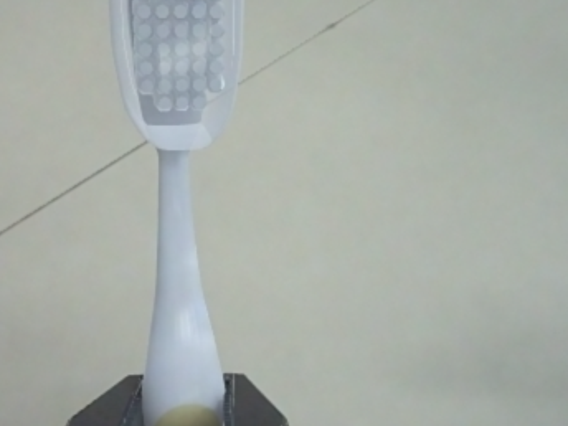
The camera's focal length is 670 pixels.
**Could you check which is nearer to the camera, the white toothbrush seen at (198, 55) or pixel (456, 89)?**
white toothbrush seen at (198, 55)

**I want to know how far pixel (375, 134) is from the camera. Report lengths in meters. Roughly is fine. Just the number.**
0.37

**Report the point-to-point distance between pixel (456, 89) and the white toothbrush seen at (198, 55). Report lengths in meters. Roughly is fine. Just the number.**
0.35

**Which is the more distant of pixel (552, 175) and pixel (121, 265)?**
pixel (552, 175)

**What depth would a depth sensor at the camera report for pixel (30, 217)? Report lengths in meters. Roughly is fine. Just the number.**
0.30

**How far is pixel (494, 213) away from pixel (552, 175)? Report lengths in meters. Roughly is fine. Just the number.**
0.05

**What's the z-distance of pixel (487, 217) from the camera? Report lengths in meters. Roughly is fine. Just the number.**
0.34

